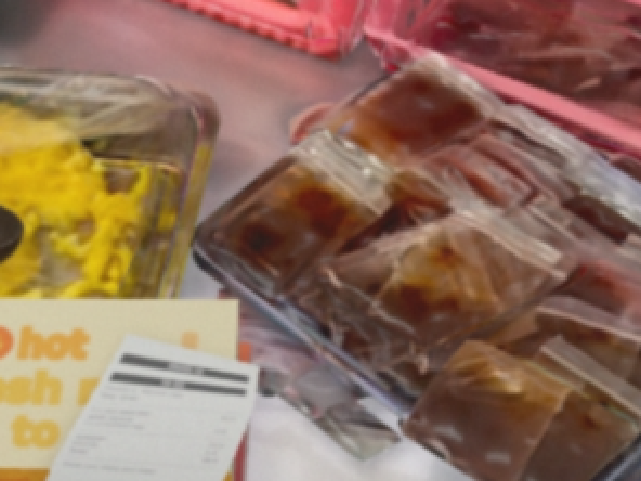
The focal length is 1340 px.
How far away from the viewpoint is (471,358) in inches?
30.07

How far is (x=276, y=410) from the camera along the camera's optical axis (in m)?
0.808

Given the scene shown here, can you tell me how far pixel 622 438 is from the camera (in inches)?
28.78

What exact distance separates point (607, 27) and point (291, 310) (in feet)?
0.963

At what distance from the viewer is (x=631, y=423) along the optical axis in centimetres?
73.5

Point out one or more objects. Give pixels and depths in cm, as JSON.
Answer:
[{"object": "brown sachet", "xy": [477, 261], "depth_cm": 80.8}]

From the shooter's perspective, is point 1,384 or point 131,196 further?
point 131,196

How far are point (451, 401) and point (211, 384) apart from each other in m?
0.147

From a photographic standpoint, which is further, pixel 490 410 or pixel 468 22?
pixel 468 22

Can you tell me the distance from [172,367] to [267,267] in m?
0.154

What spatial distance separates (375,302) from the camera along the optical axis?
800 millimetres

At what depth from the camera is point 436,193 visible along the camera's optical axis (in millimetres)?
842

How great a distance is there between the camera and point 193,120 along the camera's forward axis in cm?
89.4

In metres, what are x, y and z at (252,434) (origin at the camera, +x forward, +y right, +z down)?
(0.797, -0.040, 0.115)

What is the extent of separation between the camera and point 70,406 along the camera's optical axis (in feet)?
2.228

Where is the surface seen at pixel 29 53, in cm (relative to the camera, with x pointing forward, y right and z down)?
(101.1, -22.1, -14.3)

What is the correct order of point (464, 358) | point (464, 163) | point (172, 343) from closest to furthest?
1. point (172, 343)
2. point (464, 358)
3. point (464, 163)

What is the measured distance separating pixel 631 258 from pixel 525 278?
0.068 m
